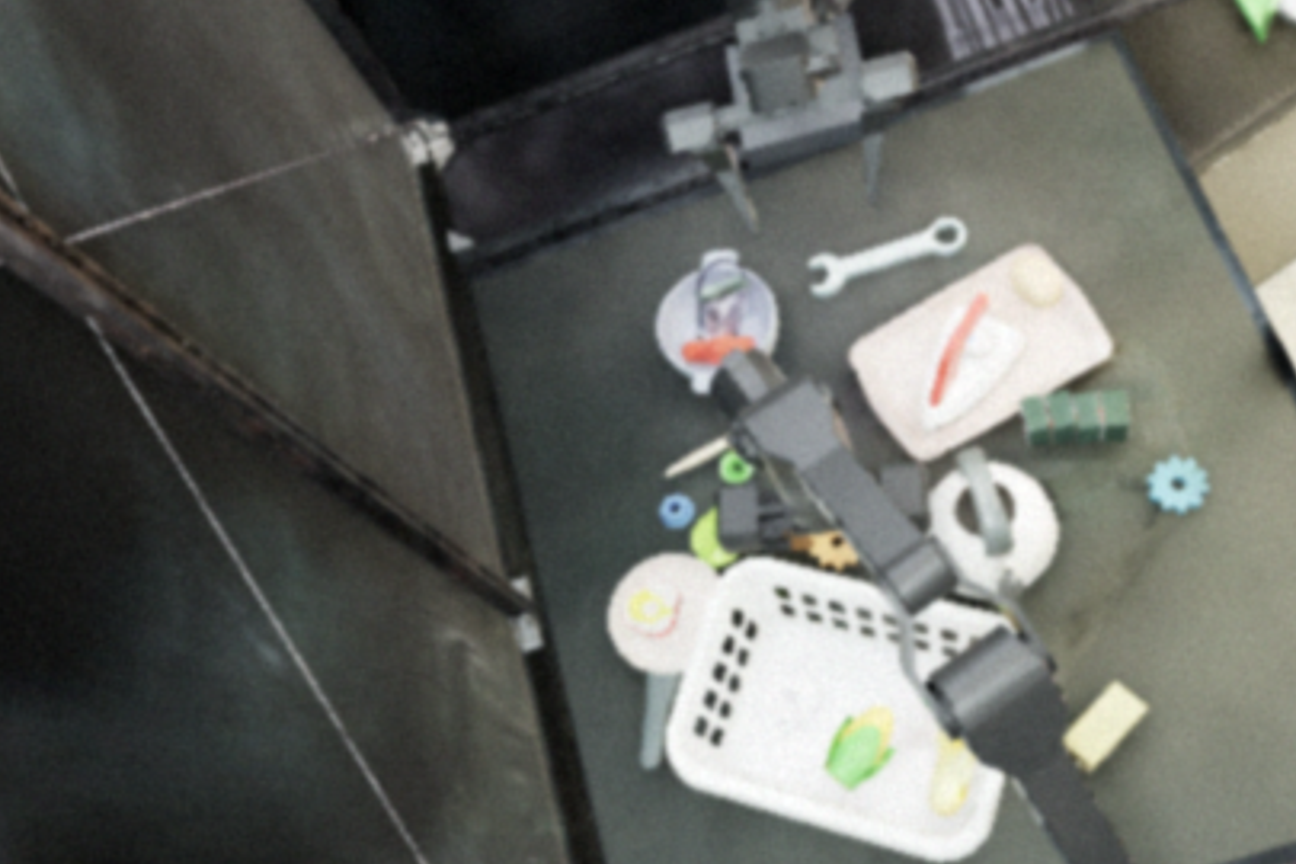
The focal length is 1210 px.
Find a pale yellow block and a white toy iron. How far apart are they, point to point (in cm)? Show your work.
Pale yellow block: pixel (1115, 721), depth ≈ 102.5 cm
White toy iron: pixel (968, 340), depth ≈ 115.0 cm
Offset in the image plane ≈ 36.1 cm
Depth offset = 115.0 - 102.5 = 12.5 cm
Straight-line distance = sqrt(offset in the image plane^2 + depth offset^2) = sqrt(36.1^2 + 12.5^2) = 38.2 cm
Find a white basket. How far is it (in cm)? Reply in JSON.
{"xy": [843, 660], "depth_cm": 111.2}
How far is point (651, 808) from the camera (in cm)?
111.1
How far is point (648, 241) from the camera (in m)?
1.307
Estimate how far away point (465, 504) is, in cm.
114.1
